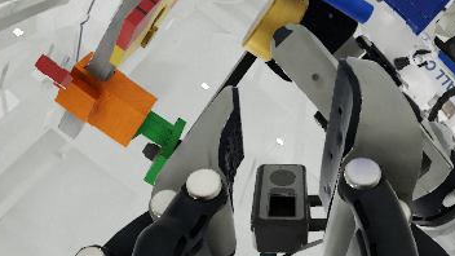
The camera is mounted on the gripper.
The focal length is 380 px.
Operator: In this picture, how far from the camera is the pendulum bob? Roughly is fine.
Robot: About 0.18 meters.
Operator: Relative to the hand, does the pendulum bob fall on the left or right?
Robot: Left.
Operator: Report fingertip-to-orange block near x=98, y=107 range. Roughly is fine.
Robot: About 0.13 meters.
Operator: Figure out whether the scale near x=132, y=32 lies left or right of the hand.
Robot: Left.
